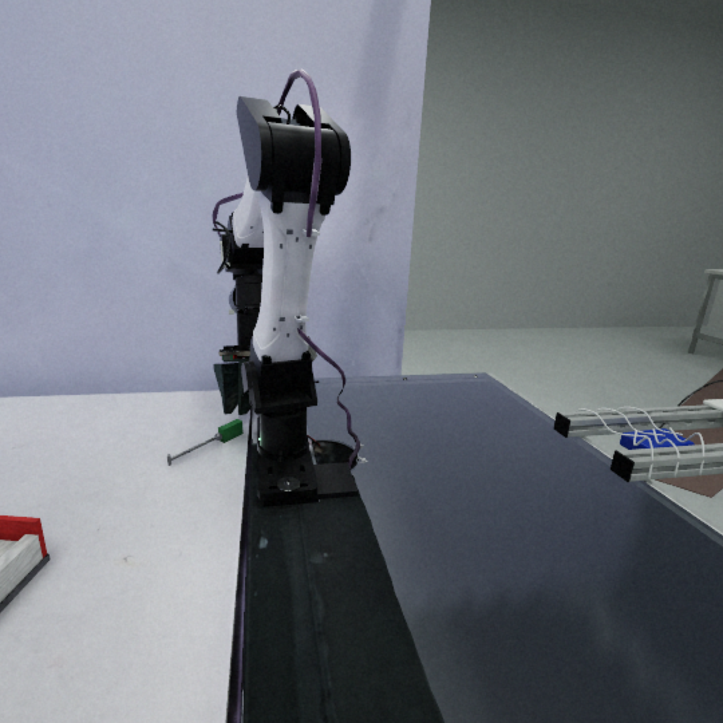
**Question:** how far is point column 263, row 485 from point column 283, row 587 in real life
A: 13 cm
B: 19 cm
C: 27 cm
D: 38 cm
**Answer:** A

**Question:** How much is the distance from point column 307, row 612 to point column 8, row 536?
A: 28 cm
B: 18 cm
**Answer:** A

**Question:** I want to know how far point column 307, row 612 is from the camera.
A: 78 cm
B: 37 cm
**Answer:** B

